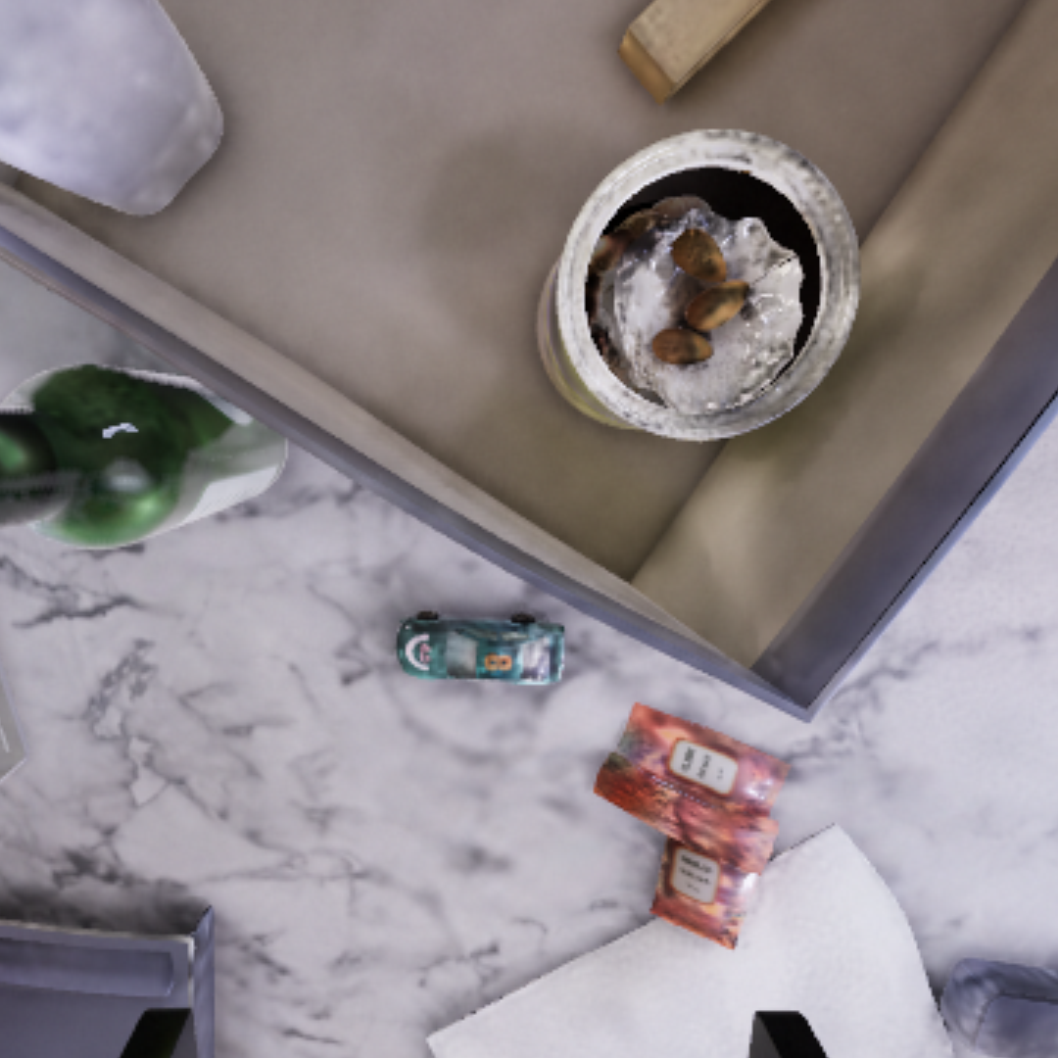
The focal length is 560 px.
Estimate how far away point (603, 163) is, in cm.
21.6
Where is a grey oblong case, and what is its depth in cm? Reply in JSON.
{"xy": [1030, 1006], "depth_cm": 24.4}
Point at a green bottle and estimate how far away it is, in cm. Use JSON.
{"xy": [157, 468], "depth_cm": 14.0}
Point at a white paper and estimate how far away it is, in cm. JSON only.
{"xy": [815, 941], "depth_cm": 25.6}
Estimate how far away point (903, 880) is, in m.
0.26
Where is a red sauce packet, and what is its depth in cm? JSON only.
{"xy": [727, 897], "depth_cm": 25.0}
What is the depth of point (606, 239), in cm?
18.2
